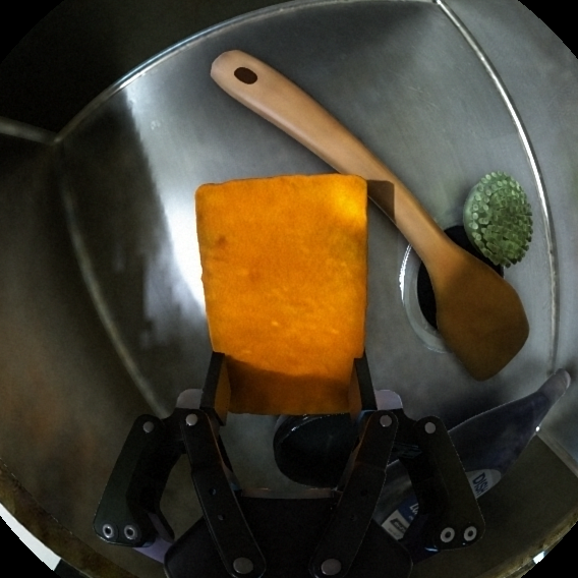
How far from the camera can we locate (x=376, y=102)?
0.134 meters

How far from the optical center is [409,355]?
0.173 m

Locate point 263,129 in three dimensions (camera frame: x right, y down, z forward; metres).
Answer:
(-0.017, -0.103, 0.142)

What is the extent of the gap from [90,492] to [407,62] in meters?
0.362

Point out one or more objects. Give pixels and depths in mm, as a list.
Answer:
- dish soap bottle [501,426]: 139 mm
- wooden spatula [483,340]: 160 mm
- orange sponge [310,322]: 108 mm
- green scrub brush [486,209]: 121 mm

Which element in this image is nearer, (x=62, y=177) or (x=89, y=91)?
(x=89, y=91)

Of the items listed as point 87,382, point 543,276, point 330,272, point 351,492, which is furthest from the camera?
point 543,276

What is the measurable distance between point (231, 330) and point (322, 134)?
4.83 inches

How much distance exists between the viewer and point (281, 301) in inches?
4.17

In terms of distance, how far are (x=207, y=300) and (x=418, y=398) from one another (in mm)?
185

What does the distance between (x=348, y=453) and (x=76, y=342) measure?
0.769 ft

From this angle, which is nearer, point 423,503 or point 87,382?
point 423,503

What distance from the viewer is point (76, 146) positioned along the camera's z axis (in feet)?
0.457

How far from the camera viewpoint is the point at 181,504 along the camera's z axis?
14.3 centimetres

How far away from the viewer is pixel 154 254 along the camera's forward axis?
0.521 ft

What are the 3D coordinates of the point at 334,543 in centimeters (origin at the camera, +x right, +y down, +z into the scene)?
(1.3, 7.4, 4.6)

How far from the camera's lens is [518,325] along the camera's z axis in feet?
0.496

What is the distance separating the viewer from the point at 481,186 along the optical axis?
121 mm
